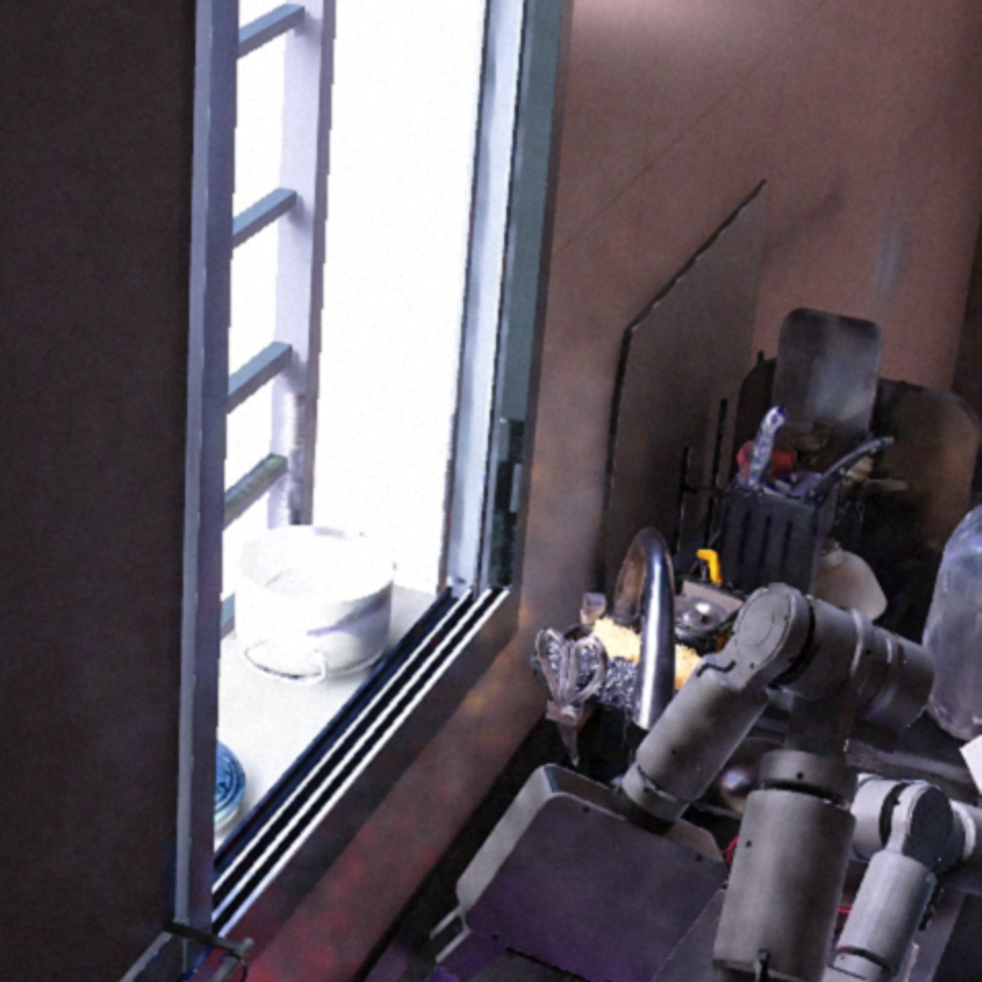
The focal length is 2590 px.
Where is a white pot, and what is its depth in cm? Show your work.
Location: (322, 620)
Endpoints: (235, 605), (391, 605)
Size in the image = 391 − 235 = 156 px
Real size ≈ 15.8 cm
Depth = focal length × real size / size in the image = 2590 × 15.8 / 156 = 262.3 cm
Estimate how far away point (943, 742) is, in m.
3.081
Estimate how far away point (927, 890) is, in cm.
208.6
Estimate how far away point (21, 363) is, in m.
1.627
